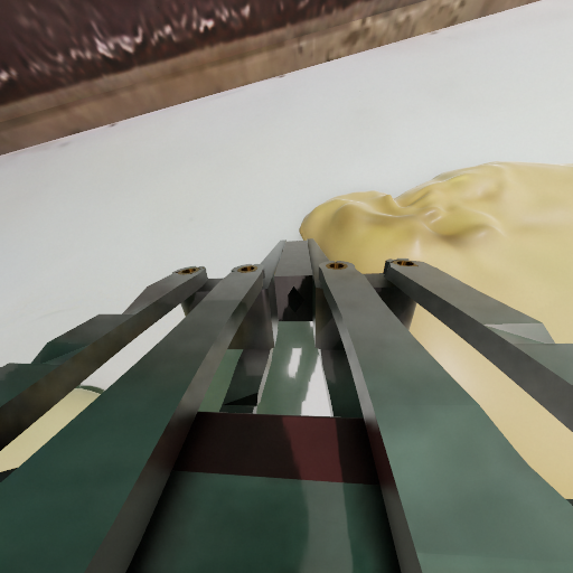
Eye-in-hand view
Is the spot at pixel (152,304) out past 7.1 centimeters from the camera?
A. No B. Yes
A
Next, the distance between the spot at pixel (392,142) and the spot at pixel (492,175).
A. 24 centimeters B. 11 centimeters C. 5 centimeters
B
depth from camera for the spot at pixel (329,169)
A. 10 centimeters B. 5 centimeters C. 18 centimeters
C
Range to the spot at pixel (163,46)?
A. 40 centimeters B. 25 centimeters C. 15 centimeters D. 64 centimeters
B
What's the distance from my viewpoint to the spot at pixel (492,175)?
A. 12 centimeters B. 19 centimeters
A
What's the distance from my viewpoint to the spot at pixel (503,112)?
A. 36 centimeters B. 19 centimeters C. 10 centimeters
B
Distance, the spot at pixel (503,112) to the spot at pixel (152,304)?
A. 73 centimeters B. 35 centimeters
B
